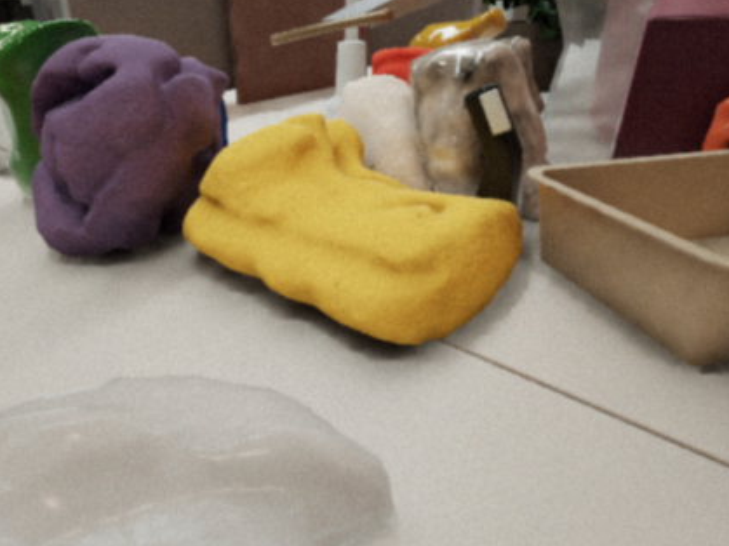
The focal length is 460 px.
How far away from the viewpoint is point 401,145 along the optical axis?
0.302 metres

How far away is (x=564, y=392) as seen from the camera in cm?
16.9

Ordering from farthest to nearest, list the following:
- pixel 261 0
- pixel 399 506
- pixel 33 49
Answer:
1. pixel 261 0
2. pixel 33 49
3. pixel 399 506

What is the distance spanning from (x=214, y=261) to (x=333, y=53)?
67.6 cm

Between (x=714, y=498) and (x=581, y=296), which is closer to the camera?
(x=714, y=498)

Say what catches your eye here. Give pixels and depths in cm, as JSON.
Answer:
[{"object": "yellow towel", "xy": [272, 228], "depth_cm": 19.7}, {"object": "purple towel", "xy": [98, 197], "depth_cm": 19.3}]

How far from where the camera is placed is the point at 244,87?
2.096 ft

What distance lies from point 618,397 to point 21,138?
33.6 centimetres

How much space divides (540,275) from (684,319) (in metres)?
0.064

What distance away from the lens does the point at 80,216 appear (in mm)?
210

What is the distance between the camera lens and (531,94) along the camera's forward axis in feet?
1.011

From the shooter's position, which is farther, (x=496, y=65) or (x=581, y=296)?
(x=496, y=65)

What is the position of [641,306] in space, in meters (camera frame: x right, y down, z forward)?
(0.100, 0.010, 0.193)

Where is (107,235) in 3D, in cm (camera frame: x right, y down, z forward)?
(-13.1, -1.9, 21.0)

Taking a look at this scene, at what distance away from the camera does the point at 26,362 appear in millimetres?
157

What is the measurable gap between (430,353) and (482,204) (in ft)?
0.251

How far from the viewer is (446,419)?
0.153 m

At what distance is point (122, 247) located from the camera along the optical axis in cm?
23.3
